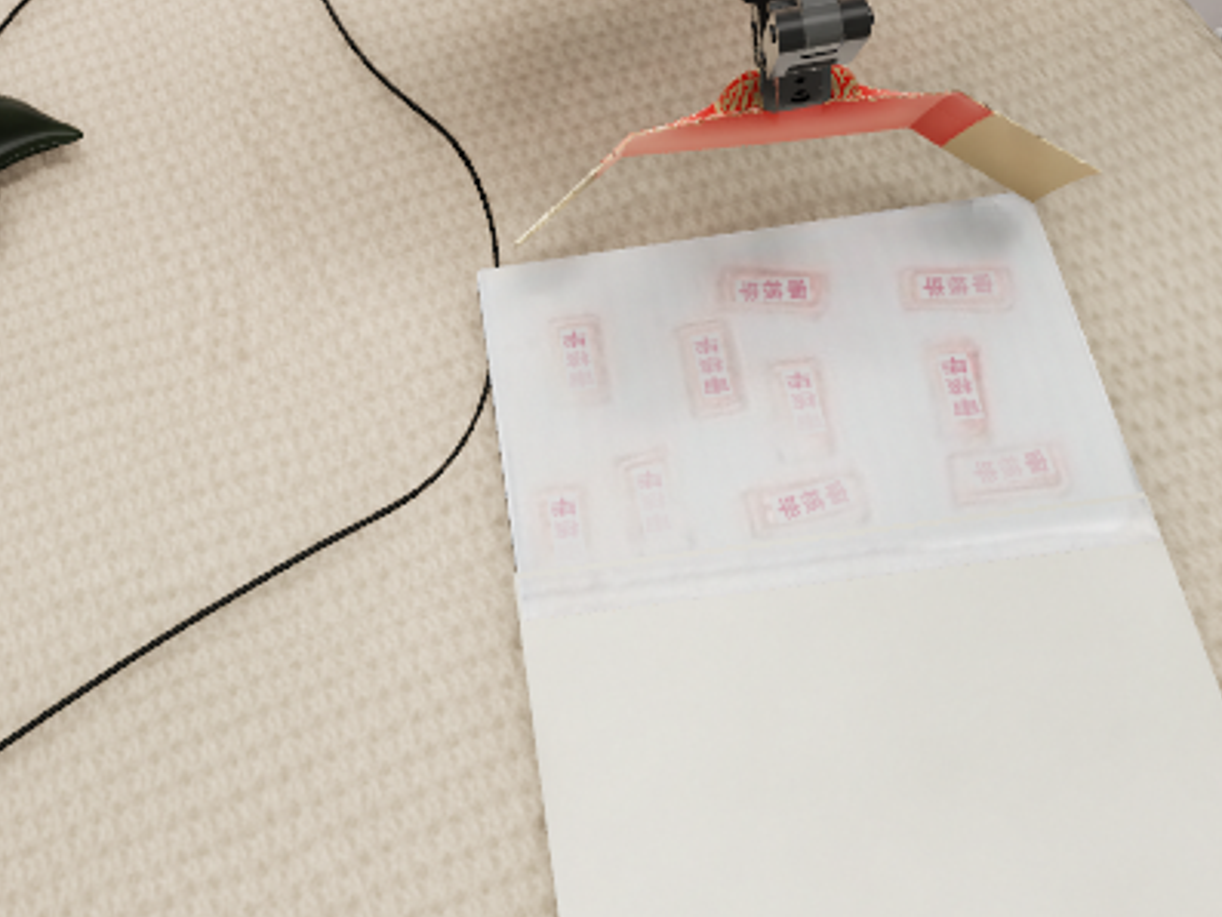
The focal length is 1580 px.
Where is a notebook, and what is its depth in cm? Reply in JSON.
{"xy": [918, 700], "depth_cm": 50.7}
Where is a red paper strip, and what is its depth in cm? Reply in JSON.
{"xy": [1008, 143], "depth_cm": 55.0}
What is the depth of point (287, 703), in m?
0.546
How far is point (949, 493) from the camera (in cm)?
54.3
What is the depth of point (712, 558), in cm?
54.3
